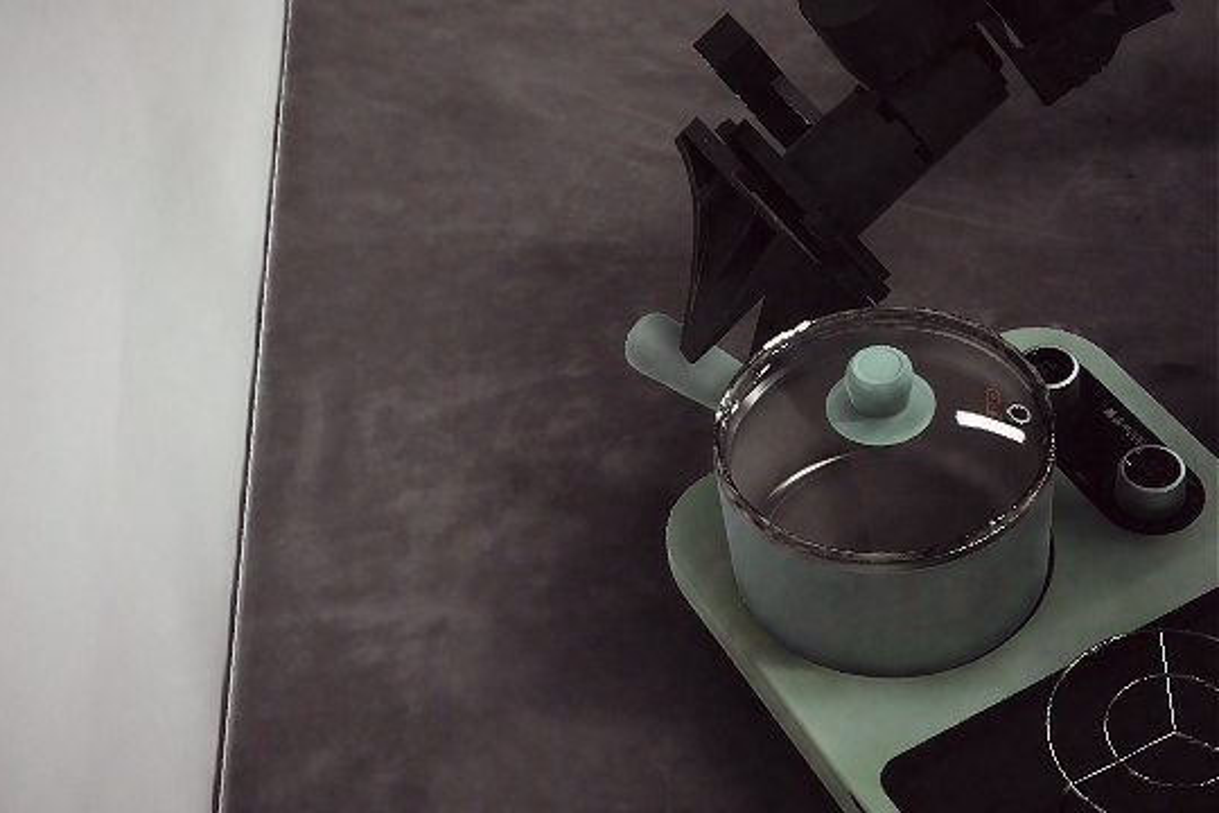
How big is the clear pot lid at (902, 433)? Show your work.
Real size ~ 15.6 cm
Edges: (713, 433), (1055, 433)
Apparent size = 1055 - 713 = 342 px
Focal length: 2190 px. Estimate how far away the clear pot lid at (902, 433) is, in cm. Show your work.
Depth = focal length * real size / apparent size = 2190 * 15.6 / 342 = 99.9 cm
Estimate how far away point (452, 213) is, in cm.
139.1
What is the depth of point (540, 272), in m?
1.340
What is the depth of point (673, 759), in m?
1.082
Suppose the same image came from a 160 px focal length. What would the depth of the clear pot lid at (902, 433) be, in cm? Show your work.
Depth = focal length * real size / apparent size = 160 * 15.6 / 342 = 7.3 cm
